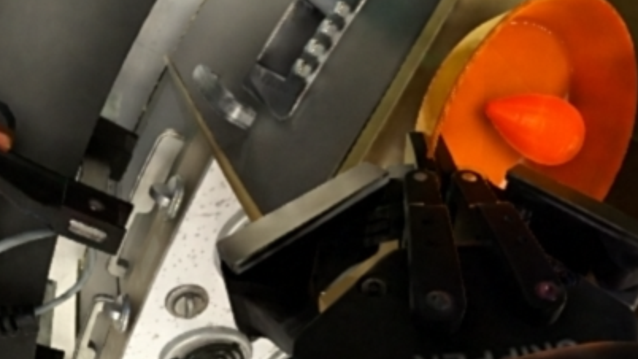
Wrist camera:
Operator question: how far should I jog the arm left/right and up/down to center on the orange toy carrot (cm)? 8.0 to the right / 0.3 up
Which way, and how far, should the hand shift sideways to be centered on the grey panel located at (361, 5) (cm)? 2.7 to the left
How far is the grey panel located at (361, 5) displaced vertically from the end effector's aim, in the end effector frame (cm)? 4.8 up
In gripper-forward terms, how far away is the orange toy carrot from the tips (cm)? Digits only. 1.4
